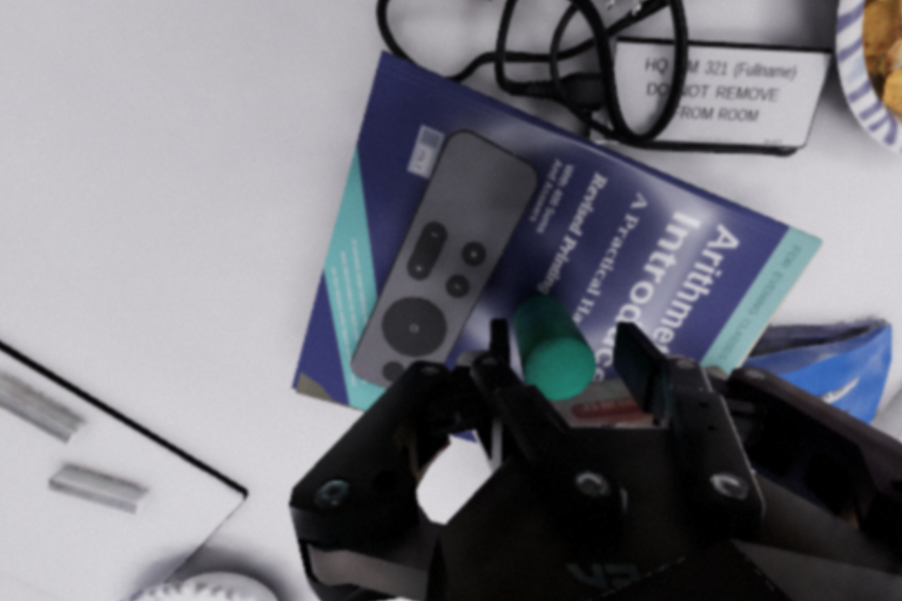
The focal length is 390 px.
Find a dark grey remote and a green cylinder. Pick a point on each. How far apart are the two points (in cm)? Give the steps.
Dark grey remote: at (484, 190), depth ≈ 18.0 cm
Green cylinder: at (556, 345), depth ≈ 15.6 cm
Offset across the image ≈ 7.5 cm
Depth offset = 18.0 - 15.6 = 2.4 cm
Distance = √(offset across the image² + depth offset²) = √(7.5² + 2.4²) = 7.9 cm
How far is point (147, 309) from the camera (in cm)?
25.2
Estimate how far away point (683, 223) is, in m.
0.195
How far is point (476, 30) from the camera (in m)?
0.203
